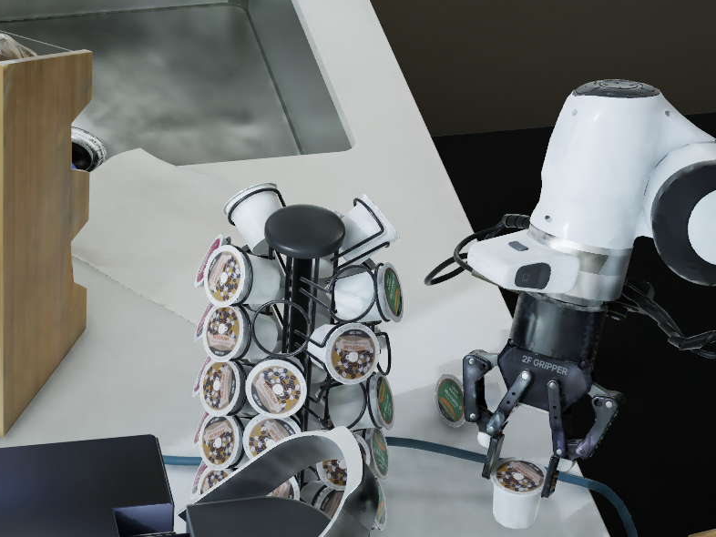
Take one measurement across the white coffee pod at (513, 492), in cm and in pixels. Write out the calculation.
True span ≈ 6.1 cm
Edge pixels: (506, 526), (522, 457)
Span in pixels = √((522 − 506)² + (526 − 457)²) = 71 px
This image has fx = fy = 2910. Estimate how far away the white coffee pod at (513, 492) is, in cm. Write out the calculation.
Depth = focal length × true span ÷ span in pixels = 2910 × 6.1 ÷ 71 = 250.0 cm
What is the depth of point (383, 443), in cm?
251.0
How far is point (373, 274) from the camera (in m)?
2.350
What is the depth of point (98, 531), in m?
2.096
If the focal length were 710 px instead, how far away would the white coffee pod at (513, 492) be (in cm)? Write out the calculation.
Depth = focal length × true span ÷ span in pixels = 710 × 6.1 ÷ 71 = 61.0 cm
